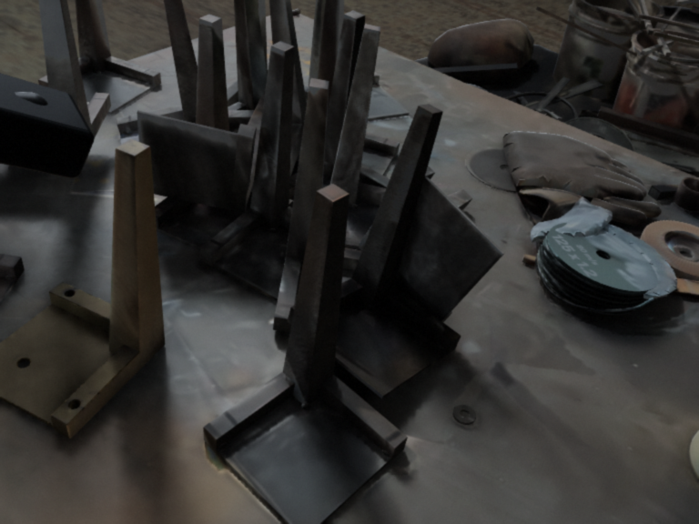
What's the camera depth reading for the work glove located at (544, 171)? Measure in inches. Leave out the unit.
33.0
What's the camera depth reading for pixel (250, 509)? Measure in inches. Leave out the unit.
19.0
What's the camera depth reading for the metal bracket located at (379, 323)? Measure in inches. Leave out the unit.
24.4
